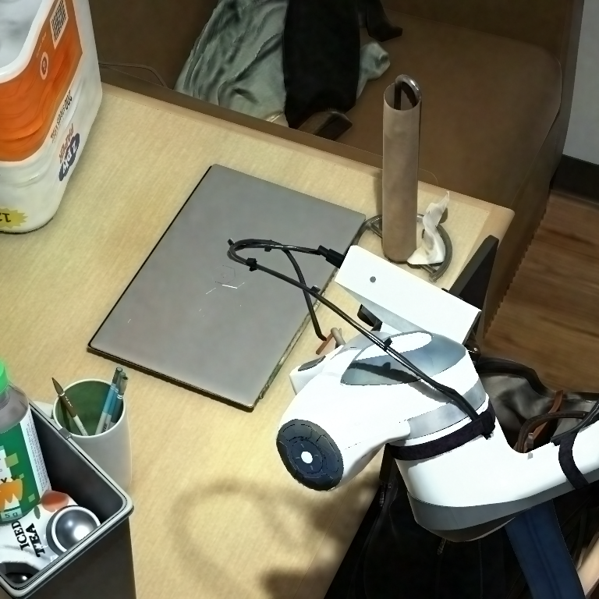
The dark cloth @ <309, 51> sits 3.0 m from the camera.
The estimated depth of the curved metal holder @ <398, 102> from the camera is 2.3 m.
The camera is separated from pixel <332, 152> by 2.7 m.
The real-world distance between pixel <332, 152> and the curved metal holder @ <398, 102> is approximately 0.4 m.
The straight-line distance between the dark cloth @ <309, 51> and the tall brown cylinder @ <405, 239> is 0.7 m.
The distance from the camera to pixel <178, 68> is 3.0 m.
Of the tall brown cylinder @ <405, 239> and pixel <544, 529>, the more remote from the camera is the tall brown cylinder @ <405, 239>.
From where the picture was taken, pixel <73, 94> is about 2.5 m away.
